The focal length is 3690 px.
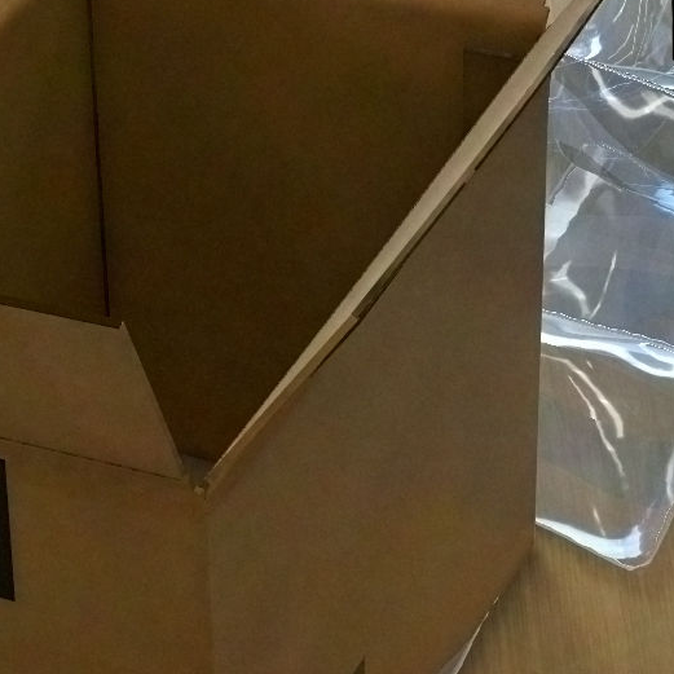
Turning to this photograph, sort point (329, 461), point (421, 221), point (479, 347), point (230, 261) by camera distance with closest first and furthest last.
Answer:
point (421, 221)
point (329, 461)
point (479, 347)
point (230, 261)

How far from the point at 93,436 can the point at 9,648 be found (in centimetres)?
12.0

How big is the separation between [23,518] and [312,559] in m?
0.129

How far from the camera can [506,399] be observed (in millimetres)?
1545

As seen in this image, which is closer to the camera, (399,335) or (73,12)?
(399,335)

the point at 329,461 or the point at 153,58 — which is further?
the point at 153,58

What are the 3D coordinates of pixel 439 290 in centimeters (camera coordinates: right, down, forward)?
(3.9, -1.8, 142.7)

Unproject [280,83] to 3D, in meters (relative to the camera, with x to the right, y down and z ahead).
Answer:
(-0.024, -0.106, 1.548)

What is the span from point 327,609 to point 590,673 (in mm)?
216

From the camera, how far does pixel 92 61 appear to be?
157.6 cm

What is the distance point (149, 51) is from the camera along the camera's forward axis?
1.563 m

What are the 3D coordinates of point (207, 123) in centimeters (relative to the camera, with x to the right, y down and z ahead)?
(-5.5, -9.1, 157.3)

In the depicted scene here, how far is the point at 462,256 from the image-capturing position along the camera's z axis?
1.445 m

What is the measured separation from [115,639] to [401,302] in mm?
182

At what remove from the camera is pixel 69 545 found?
1278 millimetres

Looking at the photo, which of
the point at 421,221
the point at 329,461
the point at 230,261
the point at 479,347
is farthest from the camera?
the point at 230,261

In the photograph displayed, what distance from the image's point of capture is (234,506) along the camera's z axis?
1273mm

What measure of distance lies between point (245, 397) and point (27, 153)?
17.6 cm

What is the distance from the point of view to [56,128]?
1560mm

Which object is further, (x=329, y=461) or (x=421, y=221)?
(x=329, y=461)

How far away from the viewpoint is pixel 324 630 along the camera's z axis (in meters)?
1.388

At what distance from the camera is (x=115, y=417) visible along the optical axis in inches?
47.78

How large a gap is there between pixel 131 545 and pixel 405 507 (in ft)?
0.674
